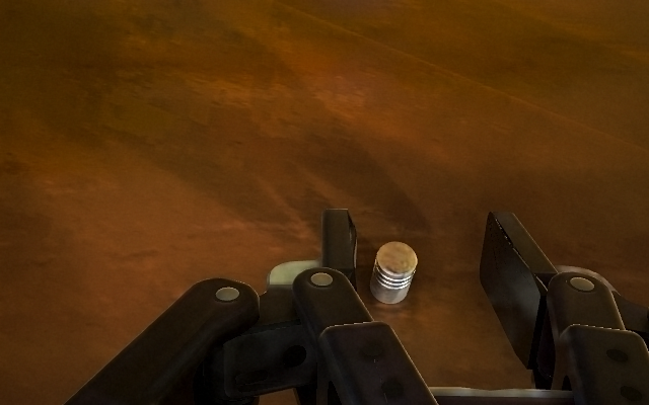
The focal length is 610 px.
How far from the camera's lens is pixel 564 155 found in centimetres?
20.8

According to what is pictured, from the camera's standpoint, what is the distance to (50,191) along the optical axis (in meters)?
0.188

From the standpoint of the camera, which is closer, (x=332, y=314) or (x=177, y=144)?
(x=332, y=314)

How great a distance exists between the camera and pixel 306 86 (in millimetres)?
220

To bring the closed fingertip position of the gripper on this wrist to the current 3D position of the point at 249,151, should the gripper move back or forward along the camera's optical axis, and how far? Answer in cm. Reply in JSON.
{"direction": "forward", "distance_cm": 3.1}

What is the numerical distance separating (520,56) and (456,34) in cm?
2.6

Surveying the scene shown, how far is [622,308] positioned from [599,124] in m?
0.111

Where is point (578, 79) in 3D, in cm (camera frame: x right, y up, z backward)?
(9.6, 4.6, -23.1)

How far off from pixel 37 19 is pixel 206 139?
90mm

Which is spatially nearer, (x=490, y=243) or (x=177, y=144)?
(x=490, y=243)

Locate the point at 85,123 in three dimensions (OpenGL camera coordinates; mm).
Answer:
(-80, 27, -204)

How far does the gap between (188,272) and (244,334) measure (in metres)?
0.065

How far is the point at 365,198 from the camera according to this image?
19.3 cm

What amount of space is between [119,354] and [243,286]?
0.093ft

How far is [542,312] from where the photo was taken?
12.8 centimetres

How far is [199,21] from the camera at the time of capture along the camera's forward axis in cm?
23.7

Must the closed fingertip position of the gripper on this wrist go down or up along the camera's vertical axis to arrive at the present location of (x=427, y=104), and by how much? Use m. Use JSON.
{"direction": "up", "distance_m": 0.045}

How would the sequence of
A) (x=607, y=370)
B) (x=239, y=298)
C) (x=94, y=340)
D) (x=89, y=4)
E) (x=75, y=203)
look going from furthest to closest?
1. (x=89, y=4)
2. (x=75, y=203)
3. (x=94, y=340)
4. (x=239, y=298)
5. (x=607, y=370)

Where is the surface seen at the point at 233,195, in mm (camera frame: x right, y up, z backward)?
(-28, 2, -191)

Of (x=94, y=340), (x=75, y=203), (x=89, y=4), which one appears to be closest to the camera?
(x=94, y=340)

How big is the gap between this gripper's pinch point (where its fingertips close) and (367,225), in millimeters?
21

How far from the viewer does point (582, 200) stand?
19.7 centimetres

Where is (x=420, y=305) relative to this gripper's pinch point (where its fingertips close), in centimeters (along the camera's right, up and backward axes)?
(0.2, -1.9, -0.3)

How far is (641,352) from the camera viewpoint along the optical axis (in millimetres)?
95

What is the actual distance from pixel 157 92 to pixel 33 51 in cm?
5.1

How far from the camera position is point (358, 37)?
237mm

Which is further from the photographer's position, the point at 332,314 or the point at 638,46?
the point at 638,46
